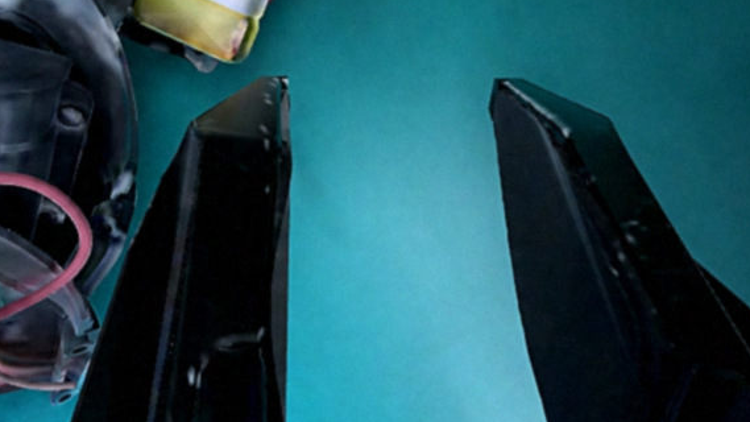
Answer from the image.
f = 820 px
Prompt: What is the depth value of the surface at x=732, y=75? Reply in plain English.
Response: It's roughly 156 mm from the lens.

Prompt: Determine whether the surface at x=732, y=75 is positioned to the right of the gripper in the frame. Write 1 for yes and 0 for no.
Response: 1

